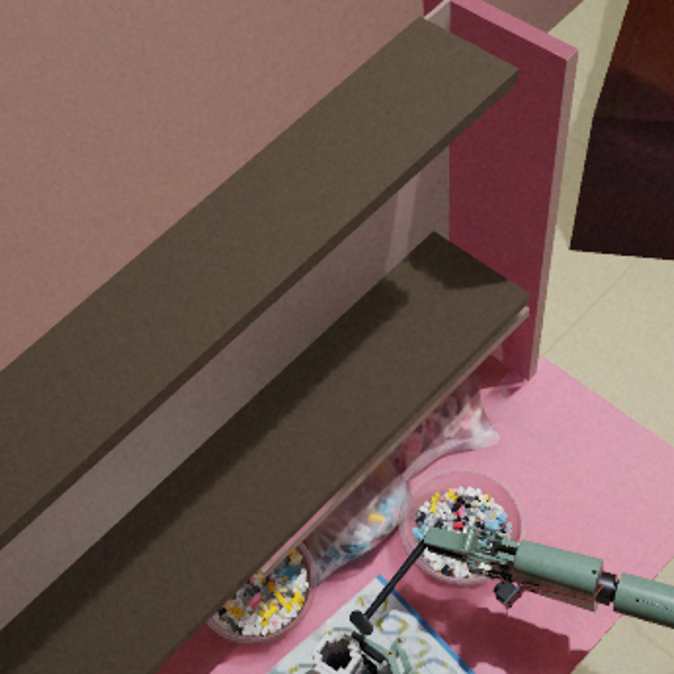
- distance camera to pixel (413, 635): 4 feet
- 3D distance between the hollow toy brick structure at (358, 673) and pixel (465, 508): 1 foot
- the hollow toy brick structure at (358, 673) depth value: 4 feet
